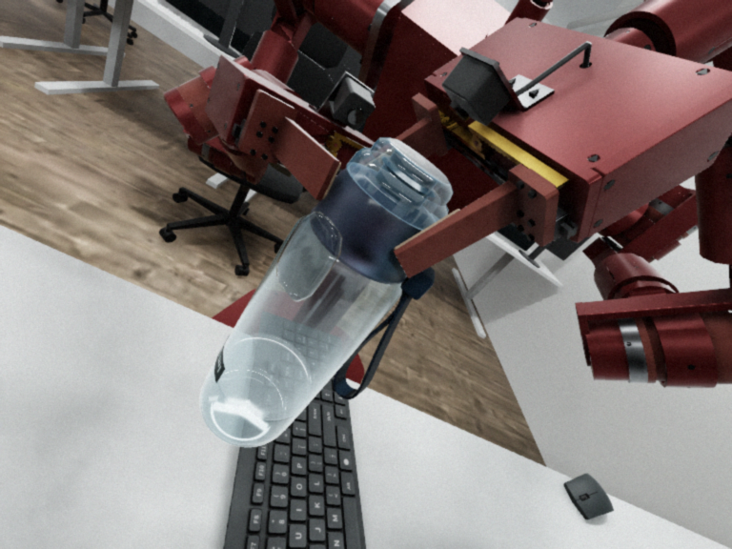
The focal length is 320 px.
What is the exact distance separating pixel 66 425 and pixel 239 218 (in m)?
1.627

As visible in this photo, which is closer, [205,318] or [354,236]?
[354,236]

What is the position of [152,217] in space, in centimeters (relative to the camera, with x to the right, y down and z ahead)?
(-108.0, -28.6, 159.1)

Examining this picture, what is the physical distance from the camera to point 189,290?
1394 mm

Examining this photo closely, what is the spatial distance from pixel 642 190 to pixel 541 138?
0.052 metres

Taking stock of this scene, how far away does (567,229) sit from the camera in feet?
0.494

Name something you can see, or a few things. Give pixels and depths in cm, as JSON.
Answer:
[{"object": "clear water bottle", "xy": [254, 380], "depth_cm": 21.6}, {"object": "dark grey computer mouse", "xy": [579, 494], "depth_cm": 56.2}]

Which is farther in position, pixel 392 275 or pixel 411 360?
pixel 411 360

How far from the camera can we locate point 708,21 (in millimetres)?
156

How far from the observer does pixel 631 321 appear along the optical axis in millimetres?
308

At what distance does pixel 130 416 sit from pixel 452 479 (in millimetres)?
407

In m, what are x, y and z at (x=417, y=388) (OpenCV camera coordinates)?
(0.294, 0.644, 1.782)

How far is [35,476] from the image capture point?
0.764 ft

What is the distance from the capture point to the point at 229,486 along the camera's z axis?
0.294 metres

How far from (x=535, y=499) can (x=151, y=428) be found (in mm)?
569

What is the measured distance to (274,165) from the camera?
48.28 inches

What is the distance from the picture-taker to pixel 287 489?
0.988ft

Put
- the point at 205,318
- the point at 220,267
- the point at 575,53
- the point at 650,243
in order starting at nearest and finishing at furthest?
the point at 575,53 < the point at 205,318 < the point at 650,243 < the point at 220,267
